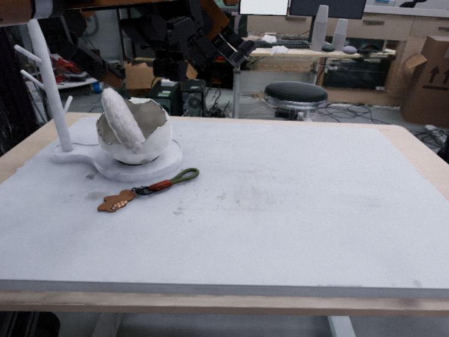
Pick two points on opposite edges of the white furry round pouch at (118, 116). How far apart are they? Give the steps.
True size ~ 11.8 cm
Edge pixels: (103, 89), (139, 151)
Apparent size = sqrt((139 - 103)**2 + (151 - 89)**2) = 72 px
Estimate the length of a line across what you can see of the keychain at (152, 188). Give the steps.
True size ~ 18.3 cm
Edge pixels: (97, 209), (199, 171)
Apparent size = sqrt((199 - 97)**2 + (209 - 171)**2) = 109 px
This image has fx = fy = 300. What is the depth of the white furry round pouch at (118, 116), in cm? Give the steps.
Depth = focal length * true size / apparent size = 300 * 11.8 / 72 = 49.2 cm
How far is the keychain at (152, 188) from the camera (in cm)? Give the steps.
Depth = focal length * true size / apparent size = 300 * 18.3 / 109 = 50.4 cm
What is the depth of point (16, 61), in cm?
132.6
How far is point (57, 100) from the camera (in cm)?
54.1
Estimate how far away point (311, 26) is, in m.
2.018
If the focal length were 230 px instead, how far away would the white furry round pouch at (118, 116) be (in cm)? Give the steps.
Depth = focal length * true size / apparent size = 230 * 11.8 / 72 = 37.7 cm
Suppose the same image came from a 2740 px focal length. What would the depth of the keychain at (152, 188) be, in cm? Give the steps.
Depth = focal length * true size / apparent size = 2740 * 18.3 / 109 = 460.0 cm
